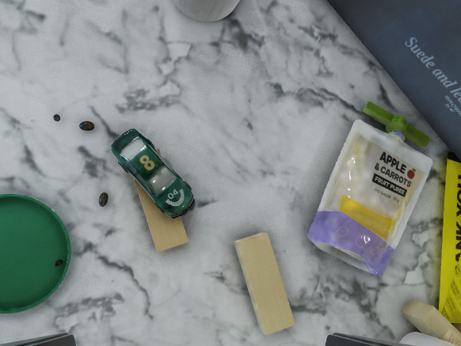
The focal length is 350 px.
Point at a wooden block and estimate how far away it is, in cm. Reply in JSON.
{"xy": [257, 246], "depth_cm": 26.8}
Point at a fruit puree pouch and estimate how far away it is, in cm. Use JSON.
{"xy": [375, 163], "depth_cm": 27.5}
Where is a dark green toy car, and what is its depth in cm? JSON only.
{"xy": [165, 184], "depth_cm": 24.8}
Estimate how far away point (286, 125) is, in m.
0.293
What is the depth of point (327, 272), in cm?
29.1
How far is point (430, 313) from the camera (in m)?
0.272
